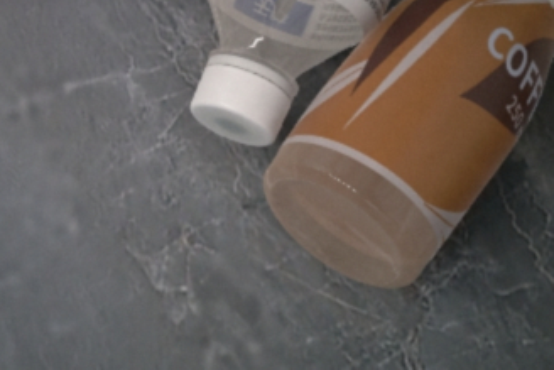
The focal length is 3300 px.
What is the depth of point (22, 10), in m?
1.101
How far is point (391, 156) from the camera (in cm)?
102.2
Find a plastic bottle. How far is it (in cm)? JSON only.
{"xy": [380, 117], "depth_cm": 102.8}
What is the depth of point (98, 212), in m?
1.080
